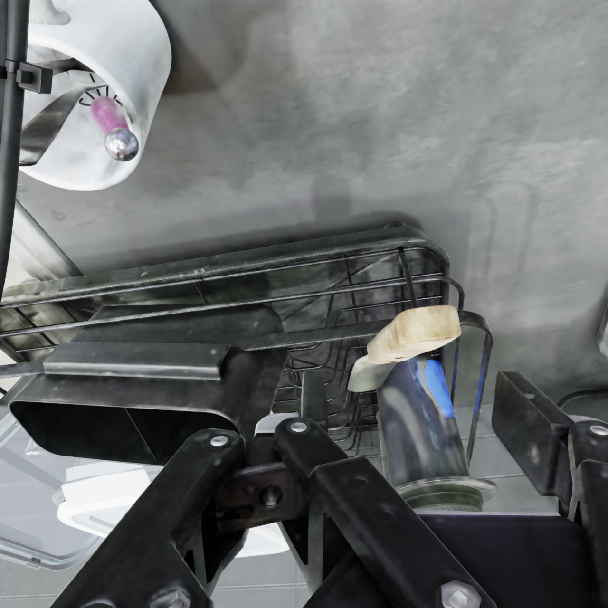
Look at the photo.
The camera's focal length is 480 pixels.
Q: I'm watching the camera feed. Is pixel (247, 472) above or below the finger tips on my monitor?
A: below
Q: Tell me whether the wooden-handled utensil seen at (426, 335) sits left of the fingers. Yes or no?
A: no
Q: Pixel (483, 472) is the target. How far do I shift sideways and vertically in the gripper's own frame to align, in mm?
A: 164 mm to the right, 257 mm down
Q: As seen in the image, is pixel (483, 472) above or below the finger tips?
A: below
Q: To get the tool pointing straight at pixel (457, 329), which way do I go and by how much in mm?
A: 28 mm to the right, 9 mm up
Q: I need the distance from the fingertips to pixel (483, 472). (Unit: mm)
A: 450 mm
